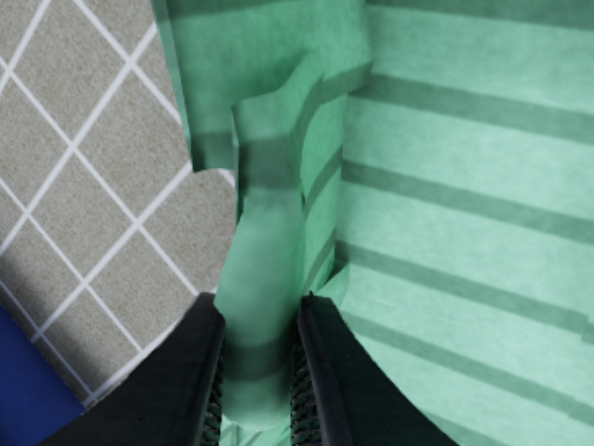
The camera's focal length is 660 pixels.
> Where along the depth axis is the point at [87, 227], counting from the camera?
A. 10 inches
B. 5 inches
A
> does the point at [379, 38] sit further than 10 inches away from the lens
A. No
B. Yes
A
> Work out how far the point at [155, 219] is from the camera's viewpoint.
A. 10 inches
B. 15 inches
A
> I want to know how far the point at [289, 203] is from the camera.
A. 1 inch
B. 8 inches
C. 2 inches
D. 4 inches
D
